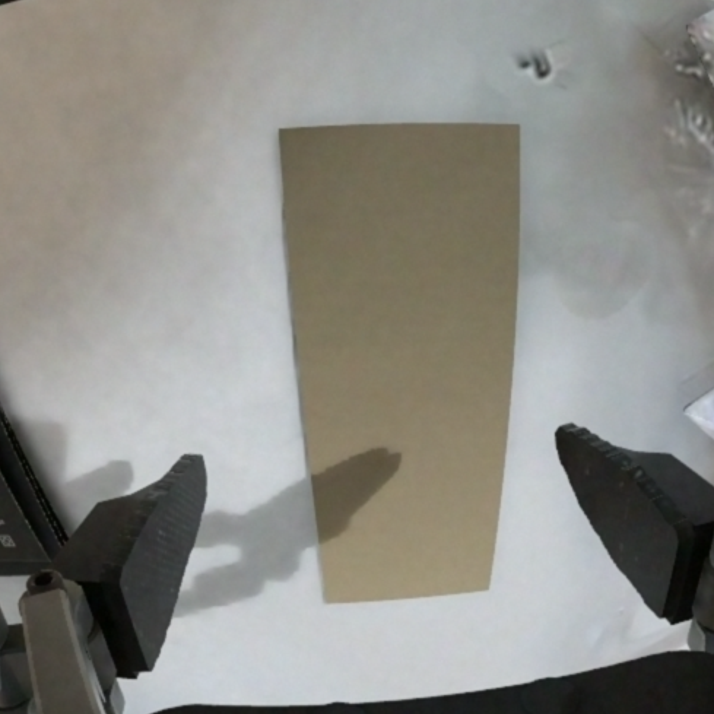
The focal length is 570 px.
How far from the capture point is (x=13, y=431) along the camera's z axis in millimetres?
175

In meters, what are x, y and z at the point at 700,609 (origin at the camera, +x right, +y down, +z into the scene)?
(0.053, 0.039, 0.070)

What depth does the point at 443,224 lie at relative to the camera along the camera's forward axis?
15.4 centimetres

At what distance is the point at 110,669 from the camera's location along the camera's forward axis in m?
0.069

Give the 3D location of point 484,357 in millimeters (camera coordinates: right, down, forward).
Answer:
(39, 0, 171)

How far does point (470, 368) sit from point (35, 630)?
14.4 centimetres

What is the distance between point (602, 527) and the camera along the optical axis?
3.98 inches

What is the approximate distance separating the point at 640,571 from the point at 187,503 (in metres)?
0.087

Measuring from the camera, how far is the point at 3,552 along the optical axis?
7.21 inches

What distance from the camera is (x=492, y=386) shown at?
175 mm

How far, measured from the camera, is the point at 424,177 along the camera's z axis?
0.487ft

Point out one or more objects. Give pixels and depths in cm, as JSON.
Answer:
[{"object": "blank tag", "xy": [421, 285], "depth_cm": 16.1}]

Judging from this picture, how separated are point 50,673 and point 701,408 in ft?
0.629

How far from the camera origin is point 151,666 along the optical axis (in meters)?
0.076
